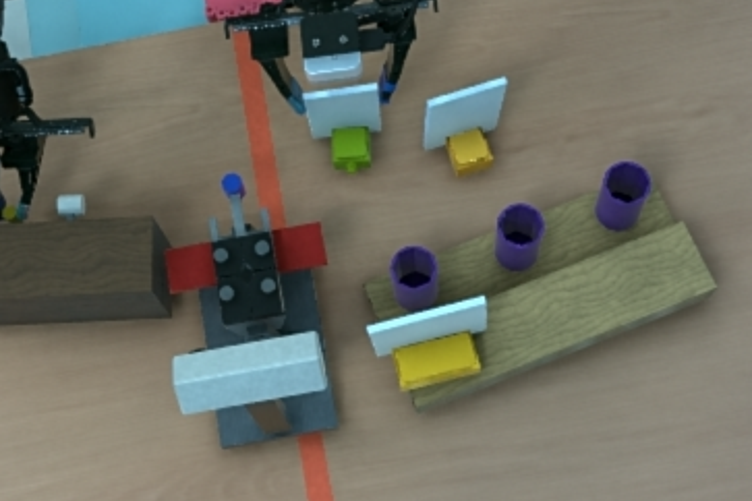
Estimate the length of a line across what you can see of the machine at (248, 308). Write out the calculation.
True size ≈ 21.6 cm
Endpoints: (239, 176), (258, 442)
Size in pixels = √((258 - 239)² + (442 - 176)²) = 267 px
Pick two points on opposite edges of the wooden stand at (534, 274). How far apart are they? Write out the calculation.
True size ≈ 12.4 cm
Endpoints: (508, 207), (566, 353)
Size in pixels = √((566 - 508)² + (353 - 207)²) = 157 px
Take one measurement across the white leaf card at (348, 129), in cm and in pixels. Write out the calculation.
True size ≈ 5.9 cm
Endpoints: (313, 135), (380, 125)
Size in pixels = √((380 - 313)² + (135 - 125)²) = 68 px
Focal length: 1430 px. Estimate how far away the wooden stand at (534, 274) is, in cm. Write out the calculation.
Depth = focal length × true size / size in pixels = 1430 × 12.4 / 157 = 112.9 cm
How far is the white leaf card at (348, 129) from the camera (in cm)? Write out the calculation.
Depth = focal length × true size / size in pixels = 1430 × 5.9 / 68 = 124.1 cm
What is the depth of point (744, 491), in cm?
111.1
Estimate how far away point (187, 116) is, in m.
1.271
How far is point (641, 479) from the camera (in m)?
1.123
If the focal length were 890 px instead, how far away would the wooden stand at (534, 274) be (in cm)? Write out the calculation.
Depth = focal length × true size / size in pixels = 890 × 12.4 / 157 = 70.3 cm
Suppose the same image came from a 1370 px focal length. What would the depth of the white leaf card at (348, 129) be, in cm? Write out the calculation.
Depth = focal length × true size / size in pixels = 1370 × 5.9 / 68 = 118.9 cm
